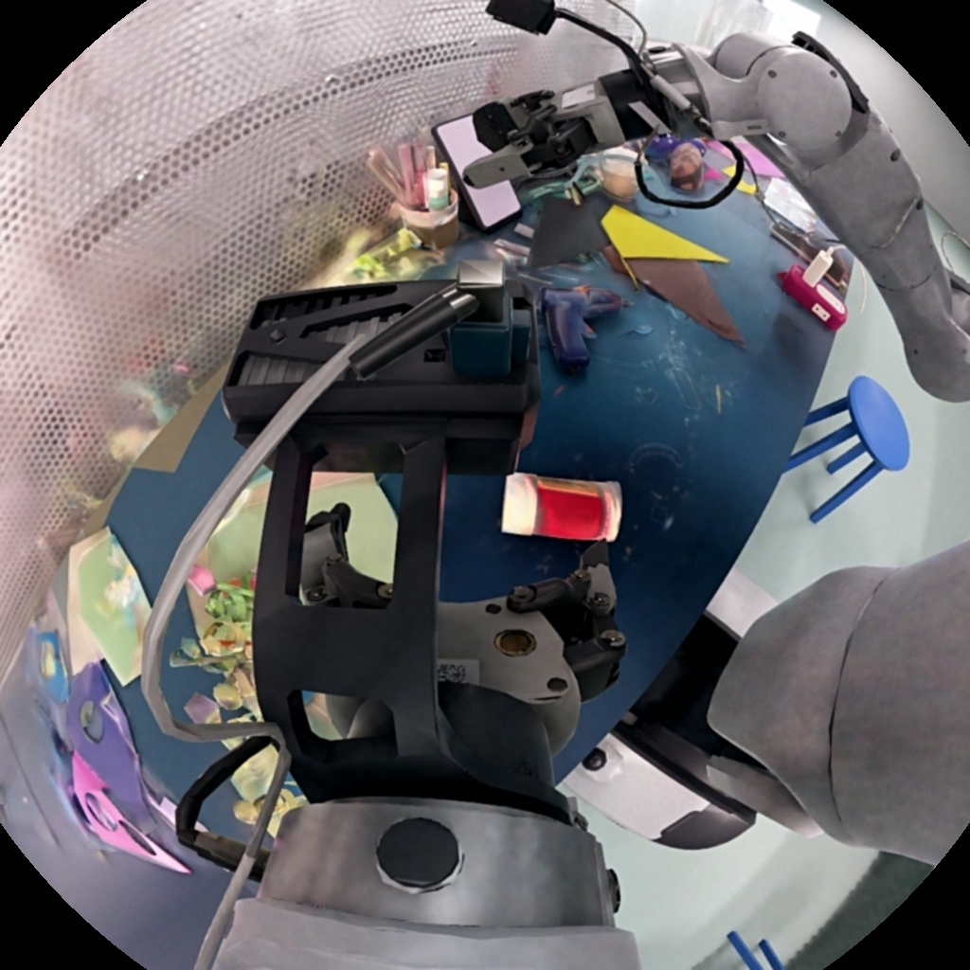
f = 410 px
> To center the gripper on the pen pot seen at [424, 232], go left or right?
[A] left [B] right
A
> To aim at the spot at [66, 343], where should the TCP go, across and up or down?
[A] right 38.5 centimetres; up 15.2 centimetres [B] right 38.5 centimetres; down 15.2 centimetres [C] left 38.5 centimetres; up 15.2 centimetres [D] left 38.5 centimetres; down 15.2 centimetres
C
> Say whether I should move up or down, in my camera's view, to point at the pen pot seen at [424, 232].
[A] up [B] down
A
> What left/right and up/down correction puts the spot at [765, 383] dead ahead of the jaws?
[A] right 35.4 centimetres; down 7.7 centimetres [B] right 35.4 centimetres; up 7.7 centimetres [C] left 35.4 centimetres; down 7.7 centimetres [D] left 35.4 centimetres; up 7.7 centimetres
B
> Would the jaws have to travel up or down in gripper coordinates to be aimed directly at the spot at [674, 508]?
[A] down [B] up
A
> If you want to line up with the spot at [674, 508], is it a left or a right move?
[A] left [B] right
B
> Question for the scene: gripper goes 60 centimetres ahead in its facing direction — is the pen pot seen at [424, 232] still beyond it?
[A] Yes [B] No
B
